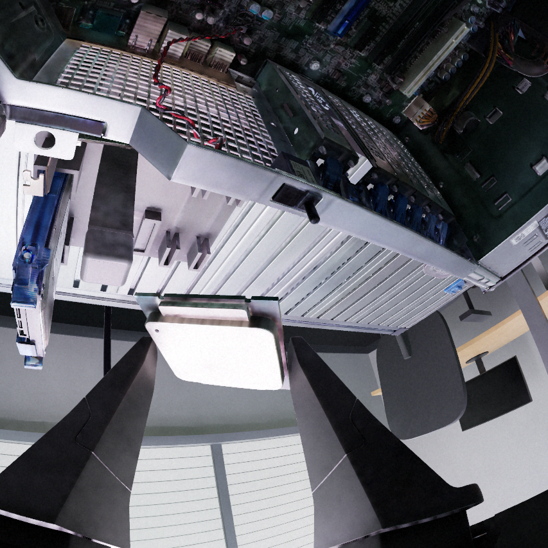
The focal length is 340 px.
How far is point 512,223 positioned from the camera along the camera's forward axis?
20.5cm

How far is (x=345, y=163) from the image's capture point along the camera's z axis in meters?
0.177

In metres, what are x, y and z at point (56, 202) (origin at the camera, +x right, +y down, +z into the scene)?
(-0.155, -0.055, 0.207)

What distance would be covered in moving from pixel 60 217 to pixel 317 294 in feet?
1.423

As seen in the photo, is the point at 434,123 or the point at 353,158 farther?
the point at 434,123

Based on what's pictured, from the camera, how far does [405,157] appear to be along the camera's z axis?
9.92 inches

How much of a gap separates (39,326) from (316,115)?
8.85 inches

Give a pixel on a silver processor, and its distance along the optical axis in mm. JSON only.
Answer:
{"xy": [238, 356], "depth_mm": 106}

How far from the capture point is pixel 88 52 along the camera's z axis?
5.37 inches

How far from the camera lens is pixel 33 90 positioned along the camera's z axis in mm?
79

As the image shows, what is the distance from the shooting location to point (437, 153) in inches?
10.42

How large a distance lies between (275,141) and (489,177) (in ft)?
0.569

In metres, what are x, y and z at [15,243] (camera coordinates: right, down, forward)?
(-0.297, -0.040, 0.313)

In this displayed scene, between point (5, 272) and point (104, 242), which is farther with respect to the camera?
point (5, 272)

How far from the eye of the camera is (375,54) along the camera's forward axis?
21.8 centimetres

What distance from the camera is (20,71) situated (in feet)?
0.294

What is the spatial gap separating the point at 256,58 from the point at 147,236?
8.56 inches
